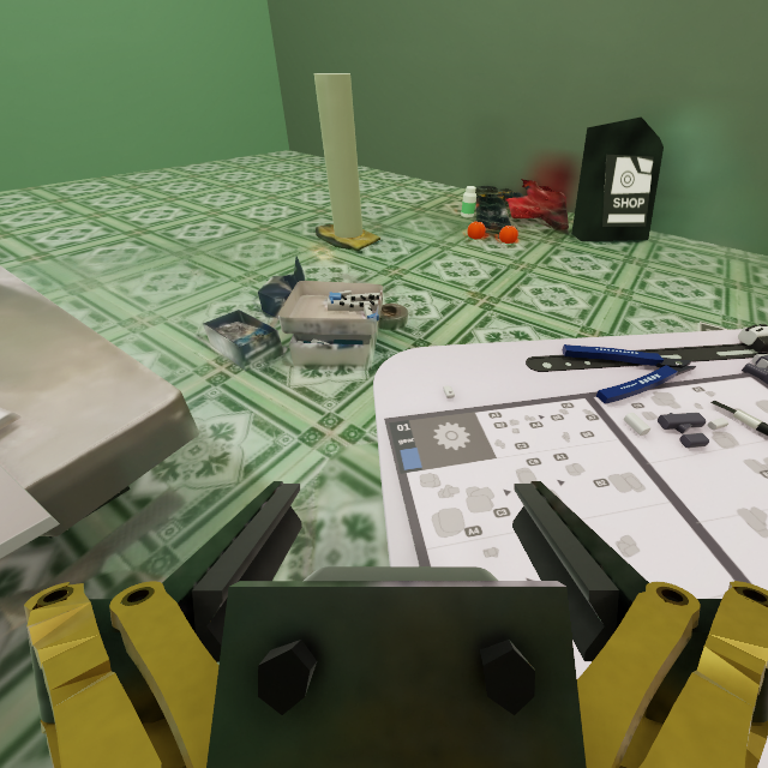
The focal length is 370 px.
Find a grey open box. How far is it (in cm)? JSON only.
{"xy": [306, 305], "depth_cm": 85.5}
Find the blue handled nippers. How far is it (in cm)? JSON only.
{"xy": [611, 395], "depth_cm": 32.4}
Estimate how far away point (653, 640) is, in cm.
7.1
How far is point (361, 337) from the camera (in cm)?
82.3
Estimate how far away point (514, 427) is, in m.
0.303
